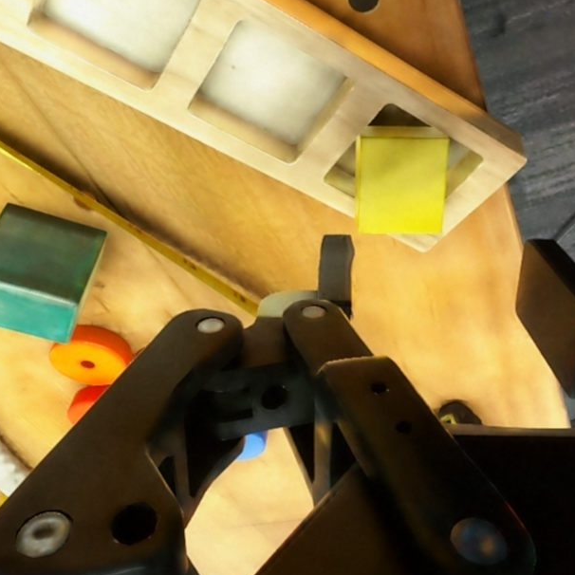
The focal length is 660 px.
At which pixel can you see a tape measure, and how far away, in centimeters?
(233,296), 26.9 centimeters

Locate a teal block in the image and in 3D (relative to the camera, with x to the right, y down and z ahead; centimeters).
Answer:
[35, 261], at (-9.2, -1.0, 24.6)

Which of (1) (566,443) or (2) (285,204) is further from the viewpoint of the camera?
(2) (285,204)

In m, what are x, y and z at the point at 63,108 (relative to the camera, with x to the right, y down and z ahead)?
(-0.076, -0.061, 0.223)

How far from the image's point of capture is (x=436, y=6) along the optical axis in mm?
185

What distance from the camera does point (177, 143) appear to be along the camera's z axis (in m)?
0.231

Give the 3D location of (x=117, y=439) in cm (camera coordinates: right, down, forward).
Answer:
(-2.3, 2.0, 9.3)

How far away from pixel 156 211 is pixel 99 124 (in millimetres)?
42

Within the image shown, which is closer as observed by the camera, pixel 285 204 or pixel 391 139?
pixel 391 139

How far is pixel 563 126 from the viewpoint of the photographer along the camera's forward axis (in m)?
1.198

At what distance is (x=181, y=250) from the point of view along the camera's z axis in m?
0.272

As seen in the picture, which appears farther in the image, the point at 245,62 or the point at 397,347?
the point at 397,347

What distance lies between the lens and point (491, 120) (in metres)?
0.208

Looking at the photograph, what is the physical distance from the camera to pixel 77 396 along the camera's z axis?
0.333 metres

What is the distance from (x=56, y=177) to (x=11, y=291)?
4.3 centimetres

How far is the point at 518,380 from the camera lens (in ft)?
1.059

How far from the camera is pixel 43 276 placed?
24.4 centimetres

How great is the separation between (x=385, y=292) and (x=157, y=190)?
0.343 feet

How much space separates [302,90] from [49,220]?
116 millimetres

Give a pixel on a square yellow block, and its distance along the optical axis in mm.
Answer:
(393, 198), 209 mm
